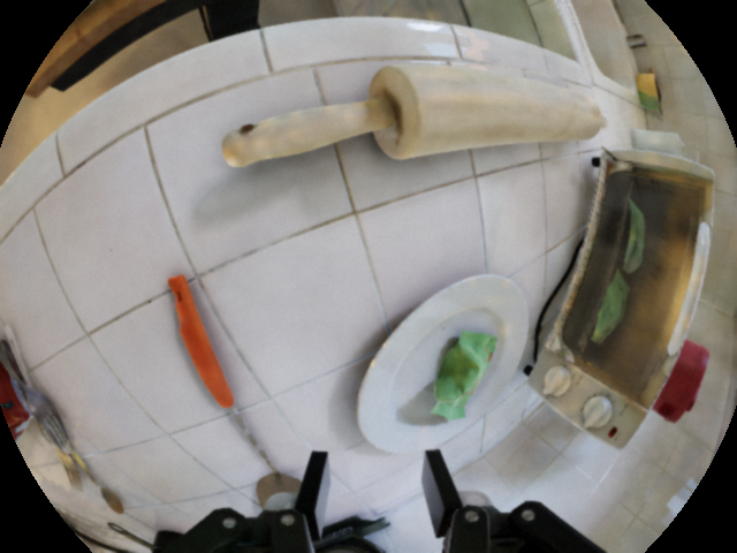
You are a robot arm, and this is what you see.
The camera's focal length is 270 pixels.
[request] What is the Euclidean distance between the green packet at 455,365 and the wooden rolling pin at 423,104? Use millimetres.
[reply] approx. 213 mm
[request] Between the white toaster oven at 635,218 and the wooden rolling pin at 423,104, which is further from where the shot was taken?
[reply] the white toaster oven
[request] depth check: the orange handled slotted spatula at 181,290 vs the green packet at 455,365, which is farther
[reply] the green packet
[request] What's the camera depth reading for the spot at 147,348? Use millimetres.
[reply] approx. 141 mm
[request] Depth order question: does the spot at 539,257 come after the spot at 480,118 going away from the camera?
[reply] yes
